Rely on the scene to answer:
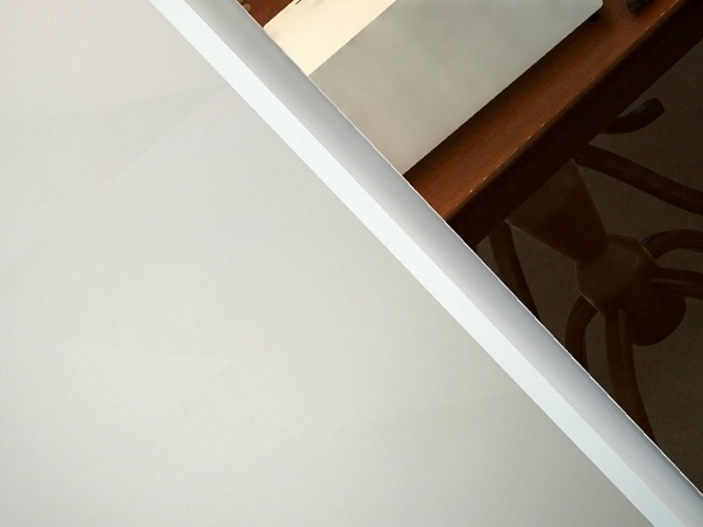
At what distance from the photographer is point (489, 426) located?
219.2 cm

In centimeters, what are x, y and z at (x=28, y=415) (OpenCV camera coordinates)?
(-22.8, 10.7, 213.9)

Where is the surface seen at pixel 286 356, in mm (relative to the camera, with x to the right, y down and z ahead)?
(-46, 65, 2144)

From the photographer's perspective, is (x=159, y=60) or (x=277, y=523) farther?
(x=277, y=523)

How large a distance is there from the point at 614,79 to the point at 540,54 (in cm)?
12.3

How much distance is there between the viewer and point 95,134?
204.6 cm

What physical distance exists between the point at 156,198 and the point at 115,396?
157 mm

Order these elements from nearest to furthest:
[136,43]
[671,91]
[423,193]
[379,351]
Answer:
1. [136,43]
2. [379,351]
3. [423,193]
4. [671,91]

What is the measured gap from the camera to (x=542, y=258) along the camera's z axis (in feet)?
16.756

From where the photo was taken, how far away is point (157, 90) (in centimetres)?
203.8

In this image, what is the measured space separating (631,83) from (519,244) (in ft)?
4.854

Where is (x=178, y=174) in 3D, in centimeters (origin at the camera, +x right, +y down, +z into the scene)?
(-11.8, -6.1, 206.8)

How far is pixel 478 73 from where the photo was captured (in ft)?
12.203

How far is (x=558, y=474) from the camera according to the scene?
7.280 ft

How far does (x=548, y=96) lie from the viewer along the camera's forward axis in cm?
368.7

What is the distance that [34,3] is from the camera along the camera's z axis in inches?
78.64

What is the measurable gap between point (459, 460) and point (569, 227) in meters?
1.998

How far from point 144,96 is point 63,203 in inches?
3.78

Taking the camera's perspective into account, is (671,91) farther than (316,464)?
Yes

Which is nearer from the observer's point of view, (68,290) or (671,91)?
(68,290)

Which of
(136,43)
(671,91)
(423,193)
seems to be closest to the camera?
(136,43)

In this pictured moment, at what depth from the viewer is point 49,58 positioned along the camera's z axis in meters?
2.017

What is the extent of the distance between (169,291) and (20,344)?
110 millimetres
